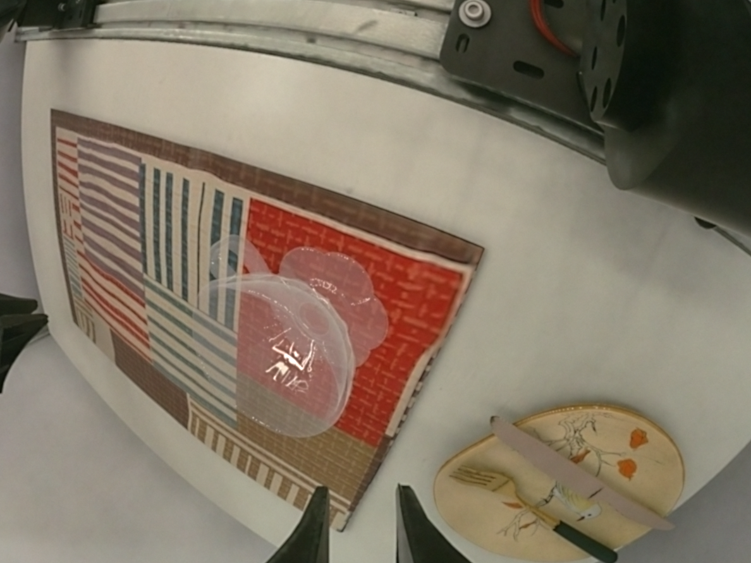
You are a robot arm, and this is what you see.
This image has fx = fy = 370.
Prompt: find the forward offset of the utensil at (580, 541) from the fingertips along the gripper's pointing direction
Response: Approx. 0.066 meters.

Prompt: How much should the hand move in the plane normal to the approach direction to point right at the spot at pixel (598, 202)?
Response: Right by 0.129 meters, up by 0.134 meters.

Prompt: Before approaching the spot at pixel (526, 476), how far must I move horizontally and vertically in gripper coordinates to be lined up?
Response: Right by 0.130 meters, down by 0.067 meters.

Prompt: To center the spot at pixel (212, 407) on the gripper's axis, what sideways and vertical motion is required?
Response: Left by 0.173 meters, down by 0.081 meters.

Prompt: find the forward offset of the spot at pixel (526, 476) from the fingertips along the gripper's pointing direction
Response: Approx. 0.100 meters.

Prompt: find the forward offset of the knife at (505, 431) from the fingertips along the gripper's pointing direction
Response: Approx. 0.070 meters.

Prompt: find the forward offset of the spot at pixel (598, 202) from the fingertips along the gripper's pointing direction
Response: Approx. 0.044 meters.

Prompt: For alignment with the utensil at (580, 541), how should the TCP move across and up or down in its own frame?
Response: Right by 0.180 meters, down by 0.128 meters.

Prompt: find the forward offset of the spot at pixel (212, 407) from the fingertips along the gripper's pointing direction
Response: Approx. 0.266 meters.

